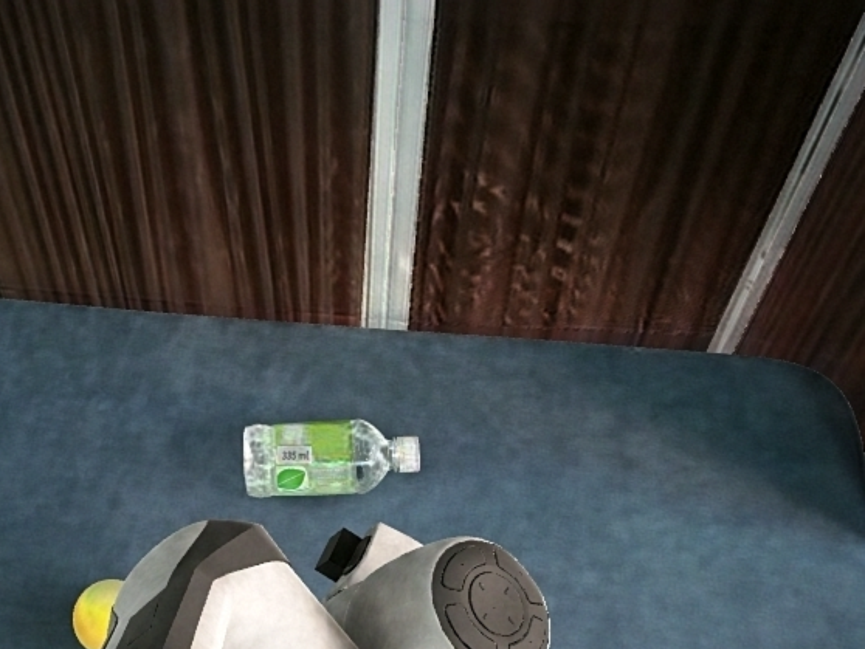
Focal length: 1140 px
**Question:** The clear plastic bottle at pixel [295, 459] — how wide is it in reality? [centimeters]
**Answer:** 6.6 centimetres

**Question:** Give me the longest visible dimension of the clear plastic bottle at pixel [295, 459]. [centimeters]
**Answer:** 14.3 centimetres

**Question:** What distance is the clear plastic bottle at pixel [295, 459] from the camera at? [centimeters]
**Answer:** 102.0 centimetres

